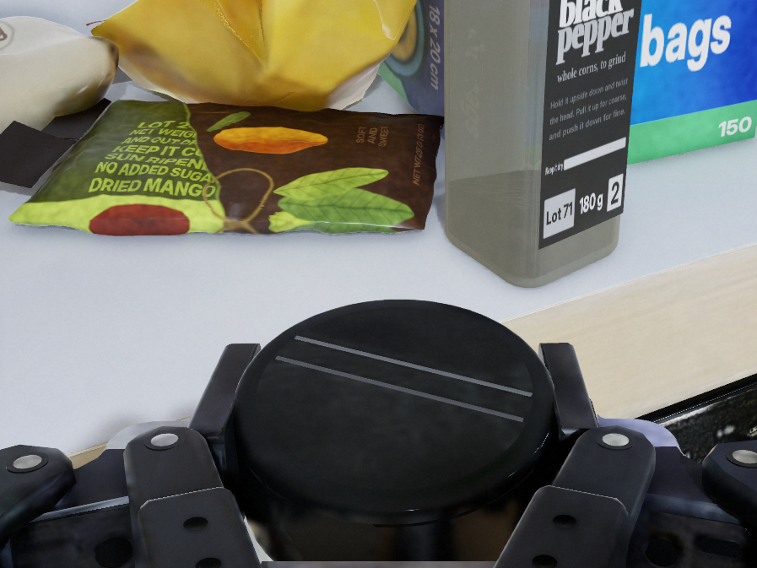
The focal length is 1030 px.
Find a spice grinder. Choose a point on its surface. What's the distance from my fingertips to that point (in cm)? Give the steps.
Where the fingertips would meet: at (400, 385), depth ≈ 20.3 cm
Spice grinder: at (554, 142), depth ≈ 34.2 cm
Ahead = object depth − fingertip depth = 34.2 − 20.3 = 13.9 cm
Right of the fingertips ≈ 4.7 cm
Down from the fingertips ≈ -5.3 cm
Distance = √(ahead² + right² + down²) = √(13.9² + 4.7² + (-5.3)²) = 15.6 cm
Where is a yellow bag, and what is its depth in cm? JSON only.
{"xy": [300, 31], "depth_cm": 42.7}
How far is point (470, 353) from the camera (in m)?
0.182
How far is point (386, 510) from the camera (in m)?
0.151
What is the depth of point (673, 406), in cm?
77.6
